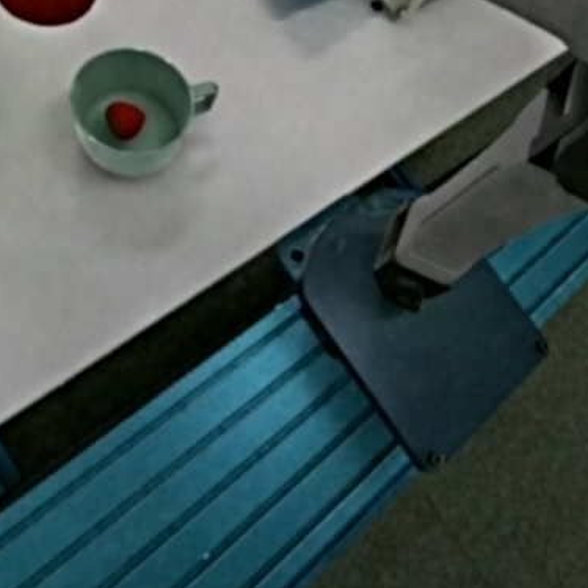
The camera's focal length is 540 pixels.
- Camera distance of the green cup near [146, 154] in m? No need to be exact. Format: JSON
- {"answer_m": 0.53}
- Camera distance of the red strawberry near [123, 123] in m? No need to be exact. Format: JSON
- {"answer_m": 0.56}
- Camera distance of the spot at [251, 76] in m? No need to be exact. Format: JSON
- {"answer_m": 0.67}
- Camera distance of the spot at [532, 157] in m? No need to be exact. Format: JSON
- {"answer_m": 0.29}
